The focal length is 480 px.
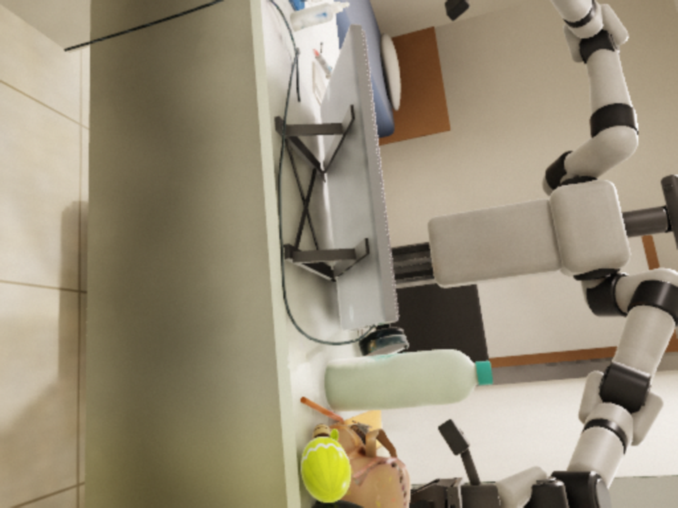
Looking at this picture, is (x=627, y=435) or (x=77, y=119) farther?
(x=77, y=119)

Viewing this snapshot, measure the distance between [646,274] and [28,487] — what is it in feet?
4.365

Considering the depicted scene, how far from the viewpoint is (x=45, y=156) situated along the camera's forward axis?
1157 mm

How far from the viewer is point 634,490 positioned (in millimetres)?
988

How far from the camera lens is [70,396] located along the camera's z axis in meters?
1.122

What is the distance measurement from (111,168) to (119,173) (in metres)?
0.017

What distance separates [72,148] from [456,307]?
1521 millimetres

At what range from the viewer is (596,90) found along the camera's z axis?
1067 millimetres

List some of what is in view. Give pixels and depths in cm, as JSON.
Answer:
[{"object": "laptop stand", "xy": [293, 252], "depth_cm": 57.7}, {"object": "lime green ornament", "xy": [329, 479], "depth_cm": 48.3}, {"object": "grey laptop", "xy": [363, 177], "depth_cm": 56.0}, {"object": "green plastic bottle", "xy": [411, 379], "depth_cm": 60.1}, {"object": "clear plastic bottle", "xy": [322, 13], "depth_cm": 72.9}]

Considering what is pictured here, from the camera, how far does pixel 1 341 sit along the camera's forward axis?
0.981 m

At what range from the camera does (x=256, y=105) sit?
2.097ft

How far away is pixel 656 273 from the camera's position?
0.960 meters

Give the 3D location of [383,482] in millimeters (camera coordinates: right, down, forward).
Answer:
(53, 274, 580)

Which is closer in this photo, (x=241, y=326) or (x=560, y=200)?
(x=241, y=326)

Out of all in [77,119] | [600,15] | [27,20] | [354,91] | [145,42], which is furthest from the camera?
[77,119]

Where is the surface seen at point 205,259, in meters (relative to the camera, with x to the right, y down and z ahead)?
(-0.171, 0.008, 0.619)

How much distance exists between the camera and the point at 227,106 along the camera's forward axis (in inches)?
25.67

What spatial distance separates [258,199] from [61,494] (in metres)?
0.902
